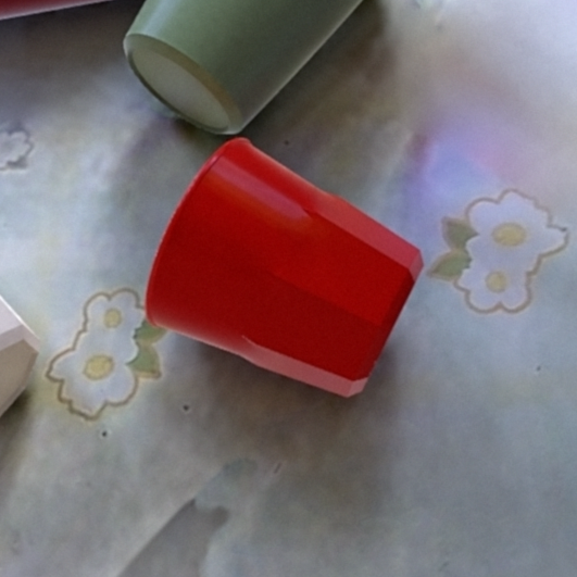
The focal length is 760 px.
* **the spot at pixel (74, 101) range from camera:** 308 mm
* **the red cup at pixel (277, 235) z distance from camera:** 207 mm
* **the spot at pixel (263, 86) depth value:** 263 mm
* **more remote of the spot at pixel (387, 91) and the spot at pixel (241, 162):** the spot at pixel (387, 91)
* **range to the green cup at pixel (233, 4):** 247 mm
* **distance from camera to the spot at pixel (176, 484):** 239 mm
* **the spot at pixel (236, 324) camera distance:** 213 mm
